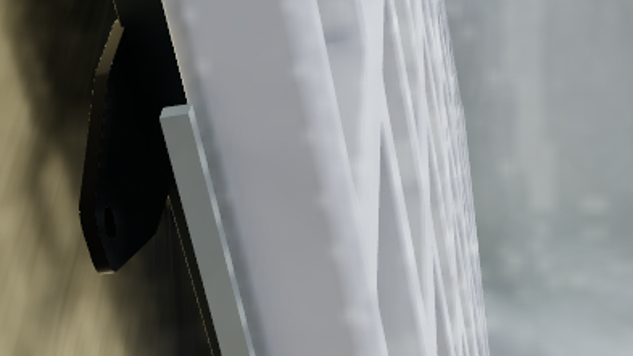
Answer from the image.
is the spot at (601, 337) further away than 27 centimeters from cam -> Yes.
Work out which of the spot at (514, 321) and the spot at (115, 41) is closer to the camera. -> It's the spot at (115, 41).
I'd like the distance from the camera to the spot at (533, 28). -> That's 44.4 centimeters.
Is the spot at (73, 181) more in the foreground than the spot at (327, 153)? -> No.
